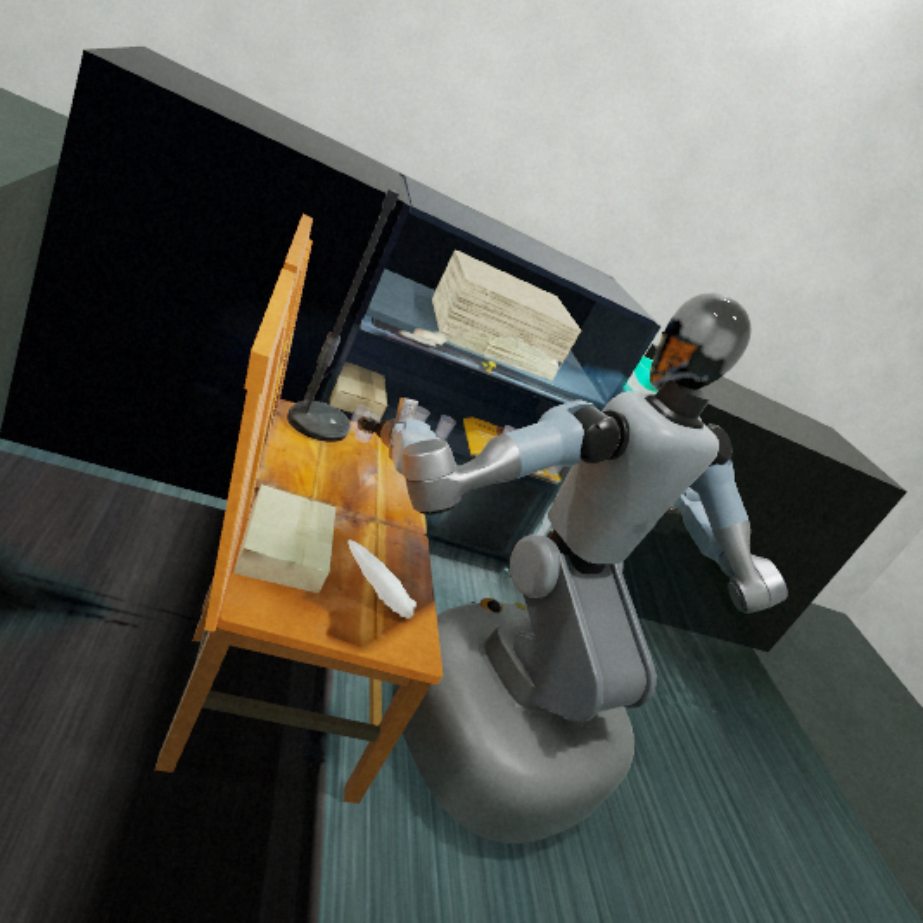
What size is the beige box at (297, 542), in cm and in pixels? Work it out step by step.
Actual size ~ 16.9 cm
Endpoints: (245, 528), (331, 552)
Apparent size = sqrt((331 - 245)**2 + (552 - 528)**2) = 89 px
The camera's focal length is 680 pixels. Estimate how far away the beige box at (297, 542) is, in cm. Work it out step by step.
Depth = focal length * actual size / apparent size = 680 * 16.9 / 89 = 129.1 cm
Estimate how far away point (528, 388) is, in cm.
204.0
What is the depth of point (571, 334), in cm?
202.7
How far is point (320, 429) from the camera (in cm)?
180.0
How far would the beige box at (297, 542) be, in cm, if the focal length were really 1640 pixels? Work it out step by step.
Depth = focal length * actual size / apparent size = 1640 * 16.9 / 89 = 311.4 cm
